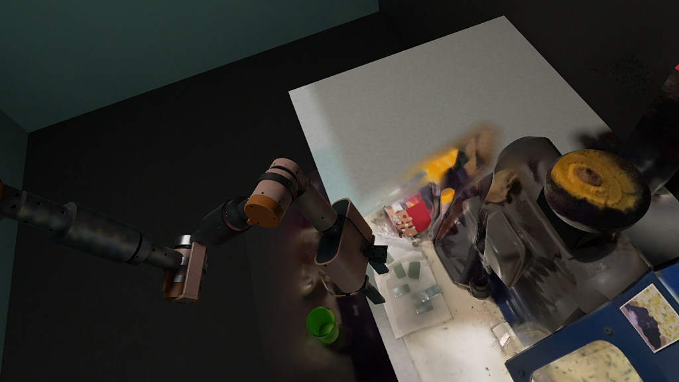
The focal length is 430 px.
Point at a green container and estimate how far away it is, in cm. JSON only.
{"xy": [324, 319], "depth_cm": 134.8}
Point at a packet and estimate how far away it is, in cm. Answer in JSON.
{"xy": [416, 205], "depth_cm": 92.5}
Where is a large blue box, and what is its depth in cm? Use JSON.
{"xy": [664, 365], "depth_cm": 44.7}
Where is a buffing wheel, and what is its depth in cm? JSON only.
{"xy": [592, 187], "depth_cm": 62.4}
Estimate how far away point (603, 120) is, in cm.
104.8
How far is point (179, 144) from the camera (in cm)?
223.7
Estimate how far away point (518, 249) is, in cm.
71.9
